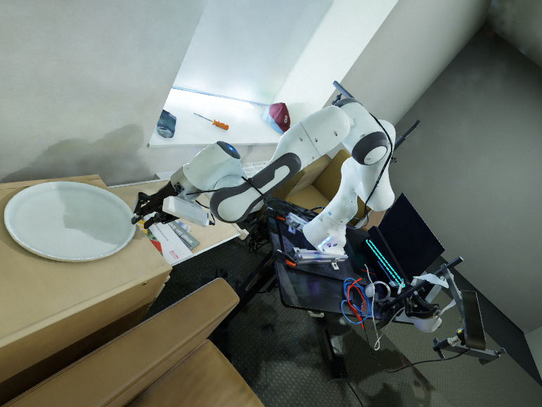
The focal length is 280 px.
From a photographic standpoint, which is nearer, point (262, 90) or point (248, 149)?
point (248, 149)

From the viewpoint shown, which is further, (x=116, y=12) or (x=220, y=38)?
(x=220, y=38)

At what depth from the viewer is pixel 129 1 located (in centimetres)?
74.3

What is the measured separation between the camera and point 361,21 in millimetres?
1745

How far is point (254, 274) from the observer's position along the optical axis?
4.503 ft

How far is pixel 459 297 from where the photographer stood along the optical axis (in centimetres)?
89.2

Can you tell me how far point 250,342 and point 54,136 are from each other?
52.50 inches

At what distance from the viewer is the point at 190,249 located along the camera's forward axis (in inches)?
38.24

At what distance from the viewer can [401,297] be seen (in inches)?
45.53

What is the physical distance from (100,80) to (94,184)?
11.70 inches

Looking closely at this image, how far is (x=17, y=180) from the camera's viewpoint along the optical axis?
91.3cm

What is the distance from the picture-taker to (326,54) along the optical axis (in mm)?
1910

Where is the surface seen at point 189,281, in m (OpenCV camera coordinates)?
(-0.461, 0.458, 1.723)

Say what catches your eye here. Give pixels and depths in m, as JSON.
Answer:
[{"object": "dark red baseball cap", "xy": [275, 110], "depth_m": 1.969}, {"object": "dark rectangular packet", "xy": [190, 243], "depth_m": 0.988}, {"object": "white plate", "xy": [43, 215], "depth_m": 0.766}]

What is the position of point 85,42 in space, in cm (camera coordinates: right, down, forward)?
(-44.4, -39.4, 75.2)

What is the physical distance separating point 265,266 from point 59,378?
64.5 centimetres

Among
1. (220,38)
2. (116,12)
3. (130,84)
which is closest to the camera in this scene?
(116,12)

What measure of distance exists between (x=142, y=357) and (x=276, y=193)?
158.6 centimetres
